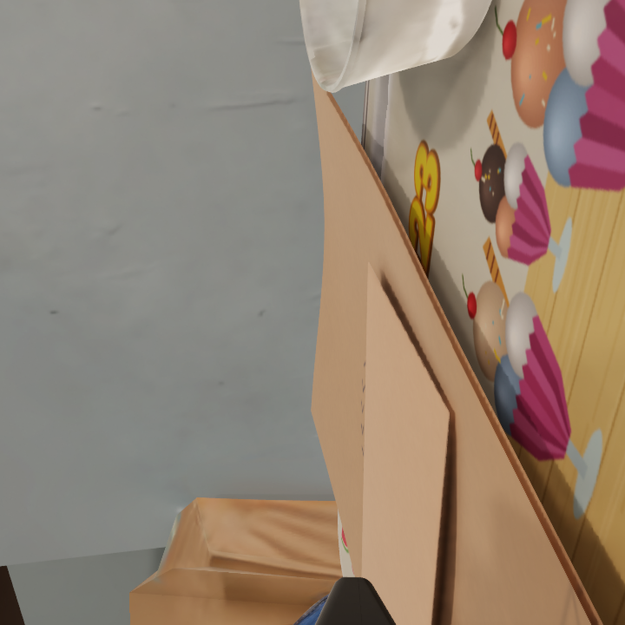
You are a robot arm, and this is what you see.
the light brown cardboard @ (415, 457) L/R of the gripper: right
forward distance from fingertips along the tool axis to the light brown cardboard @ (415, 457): 0.203 m
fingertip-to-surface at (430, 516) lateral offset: right by 0.036 m
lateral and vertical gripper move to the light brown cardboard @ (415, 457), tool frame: right by 0.032 m, down by 0.102 m
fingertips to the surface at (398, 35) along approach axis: 0.190 m
